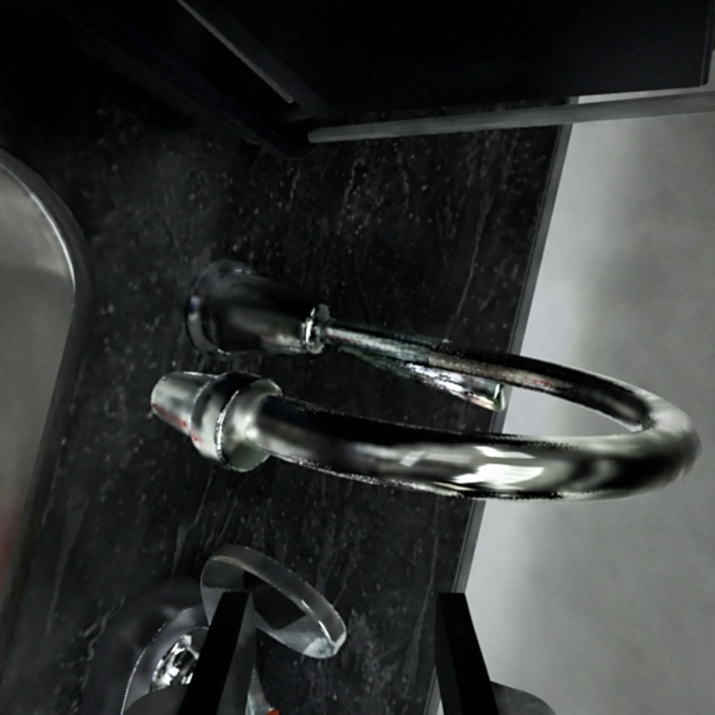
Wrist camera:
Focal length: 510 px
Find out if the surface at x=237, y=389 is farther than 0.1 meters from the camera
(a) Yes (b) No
b
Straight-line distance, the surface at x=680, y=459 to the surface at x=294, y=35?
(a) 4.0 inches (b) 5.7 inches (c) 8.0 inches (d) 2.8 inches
a
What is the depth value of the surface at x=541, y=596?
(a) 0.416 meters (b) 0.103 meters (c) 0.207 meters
c
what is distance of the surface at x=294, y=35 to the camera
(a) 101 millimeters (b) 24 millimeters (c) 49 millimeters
a
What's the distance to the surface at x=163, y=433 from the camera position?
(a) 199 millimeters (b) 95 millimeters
a
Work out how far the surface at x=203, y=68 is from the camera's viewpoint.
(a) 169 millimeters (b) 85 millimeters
a
